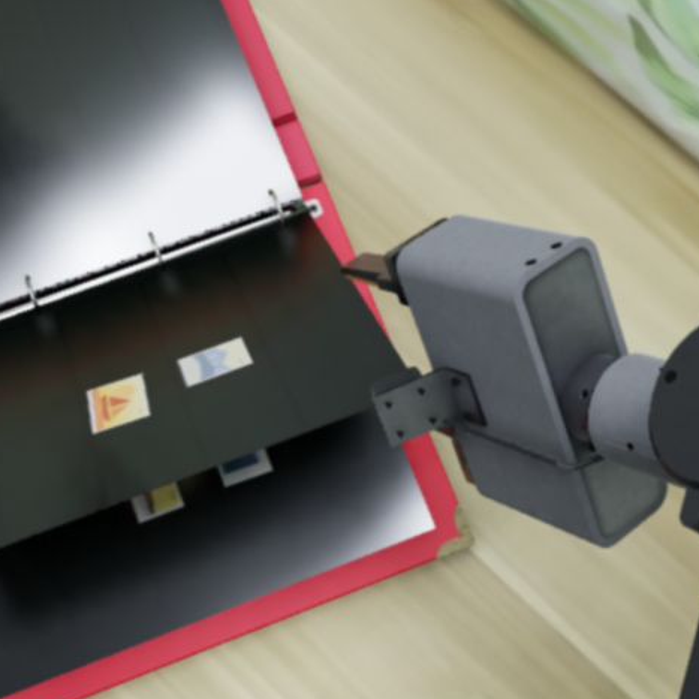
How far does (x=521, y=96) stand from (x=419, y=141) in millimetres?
77

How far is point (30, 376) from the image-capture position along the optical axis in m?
0.833

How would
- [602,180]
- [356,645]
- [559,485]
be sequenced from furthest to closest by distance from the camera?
[602,180] → [356,645] → [559,485]

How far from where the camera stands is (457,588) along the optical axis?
86.9 cm

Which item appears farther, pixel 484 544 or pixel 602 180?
pixel 602 180

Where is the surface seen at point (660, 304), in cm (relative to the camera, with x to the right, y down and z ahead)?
(20.0, -2.9, 92.3)

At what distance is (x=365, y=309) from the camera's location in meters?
0.811

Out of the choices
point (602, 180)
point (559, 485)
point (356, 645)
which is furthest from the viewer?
point (602, 180)

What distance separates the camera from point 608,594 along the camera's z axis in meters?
0.869

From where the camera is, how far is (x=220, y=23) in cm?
95.8

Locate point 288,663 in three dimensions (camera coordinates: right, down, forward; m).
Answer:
(-0.036, 0.186, 0.855)

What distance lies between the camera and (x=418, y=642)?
0.859 meters

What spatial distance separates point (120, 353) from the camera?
0.831m

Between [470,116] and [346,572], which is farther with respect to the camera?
[470,116]

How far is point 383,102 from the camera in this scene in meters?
0.960

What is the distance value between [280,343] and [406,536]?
15.3 centimetres

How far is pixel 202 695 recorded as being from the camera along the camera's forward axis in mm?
849

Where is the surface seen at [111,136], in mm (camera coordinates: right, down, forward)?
(-154, -137, 932)

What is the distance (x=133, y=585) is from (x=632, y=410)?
15.87 inches

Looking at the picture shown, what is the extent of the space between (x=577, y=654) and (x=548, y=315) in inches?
13.56

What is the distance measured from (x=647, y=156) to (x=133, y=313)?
355mm

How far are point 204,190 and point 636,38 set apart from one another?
288 mm

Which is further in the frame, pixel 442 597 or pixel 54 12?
pixel 54 12
